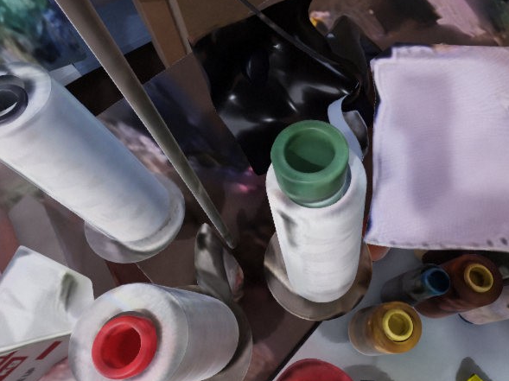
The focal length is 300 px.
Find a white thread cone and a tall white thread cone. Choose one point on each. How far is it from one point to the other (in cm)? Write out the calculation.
White thread cone: pixel (117, 362), depth ≈ 15.8 cm
Tall white thread cone: pixel (41, 144), depth ≈ 18.0 cm
Gap in the image plane ≈ 13.2 cm
Depth gap = 18.0 - 15.8 = 2.2 cm
Distance = √(gap in the image plane² + depth gap²) = √(13.2² + 2.2²) = 13.4 cm
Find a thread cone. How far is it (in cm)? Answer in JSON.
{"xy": [426, 280], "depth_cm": 25.4}
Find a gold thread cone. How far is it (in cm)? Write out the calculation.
Pixel: (381, 335)
Edges: (382, 303), (387, 354)
Apparent size = √((387 - 382)² + (354 - 303)²) = 51 px
True size ≈ 4.1 cm
Depth = focal length × true size / apparent size = 300 × 4.1 / 51 = 24.1 cm
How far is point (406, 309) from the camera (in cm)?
25.4
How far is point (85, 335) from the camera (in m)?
0.16
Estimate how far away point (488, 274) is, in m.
0.26
